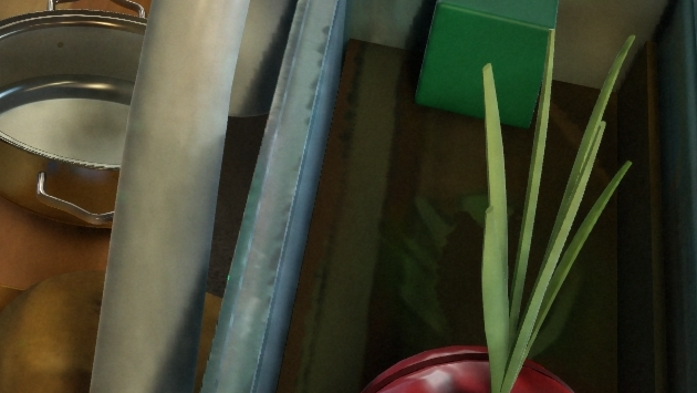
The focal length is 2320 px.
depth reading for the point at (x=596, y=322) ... 509 mm
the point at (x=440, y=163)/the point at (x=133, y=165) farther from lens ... The point at (x=440, y=163)
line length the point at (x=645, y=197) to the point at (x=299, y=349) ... 95 mm
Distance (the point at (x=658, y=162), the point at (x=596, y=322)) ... 48 mm
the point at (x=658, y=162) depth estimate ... 537 mm
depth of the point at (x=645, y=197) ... 528 mm
